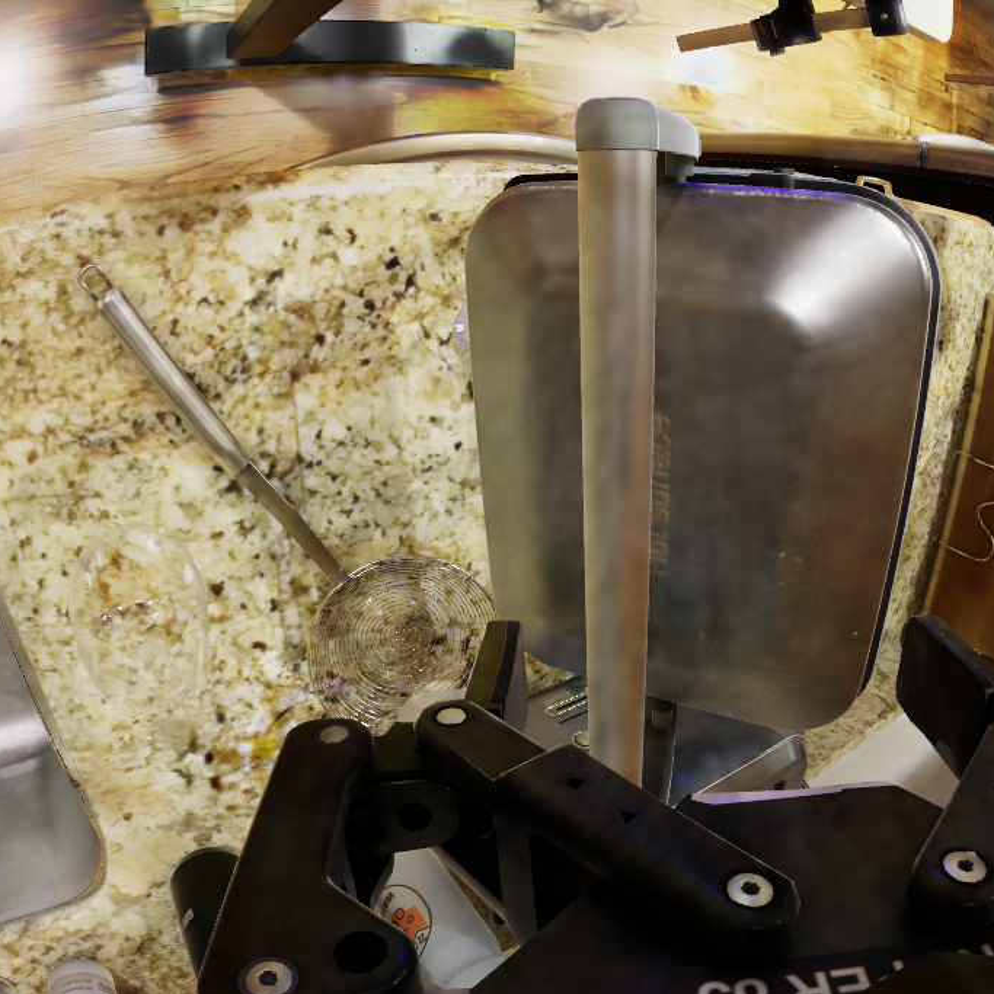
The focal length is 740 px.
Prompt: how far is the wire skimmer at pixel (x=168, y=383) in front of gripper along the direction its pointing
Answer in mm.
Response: 210 millimeters forward.

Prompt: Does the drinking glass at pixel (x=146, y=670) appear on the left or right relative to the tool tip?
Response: From what I can see, left.

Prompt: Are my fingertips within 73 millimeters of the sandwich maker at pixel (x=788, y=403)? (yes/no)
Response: No.

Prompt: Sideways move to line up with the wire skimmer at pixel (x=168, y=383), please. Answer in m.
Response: Something like 0.256 meters left.

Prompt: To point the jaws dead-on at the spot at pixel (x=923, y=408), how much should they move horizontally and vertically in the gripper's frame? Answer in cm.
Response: It's 12.2 centimeters right and 3.5 centimeters up in the gripper's frame.

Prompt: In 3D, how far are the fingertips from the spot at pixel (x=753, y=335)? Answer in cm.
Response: Close to 16.0 centimeters.

